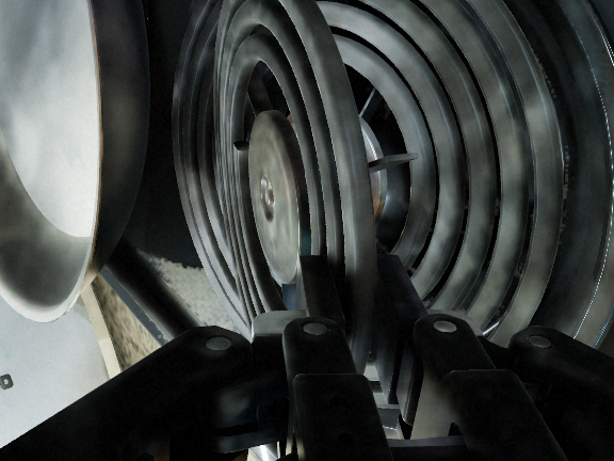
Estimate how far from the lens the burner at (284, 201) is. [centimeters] 19.3 cm
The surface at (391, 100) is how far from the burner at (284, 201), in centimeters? 5.1 cm
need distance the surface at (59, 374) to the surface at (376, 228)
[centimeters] 35.5 cm
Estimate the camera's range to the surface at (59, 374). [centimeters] 51.8 cm
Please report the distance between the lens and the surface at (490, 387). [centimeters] 9.9 cm
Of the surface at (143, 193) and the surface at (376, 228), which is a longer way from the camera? The surface at (143, 193)
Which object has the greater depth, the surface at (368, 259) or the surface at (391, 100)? The surface at (391, 100)
